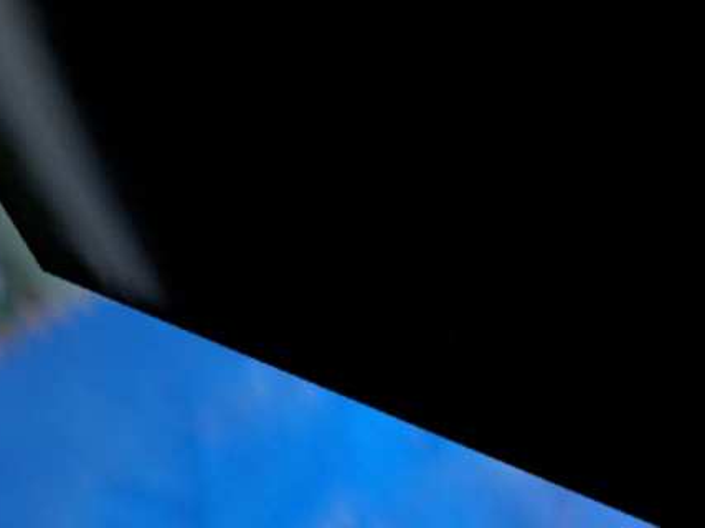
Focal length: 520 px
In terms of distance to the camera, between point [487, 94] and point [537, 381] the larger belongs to point [537, 381].
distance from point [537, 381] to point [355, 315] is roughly 1.9 ft
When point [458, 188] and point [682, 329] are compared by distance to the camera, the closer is point [682, 329].
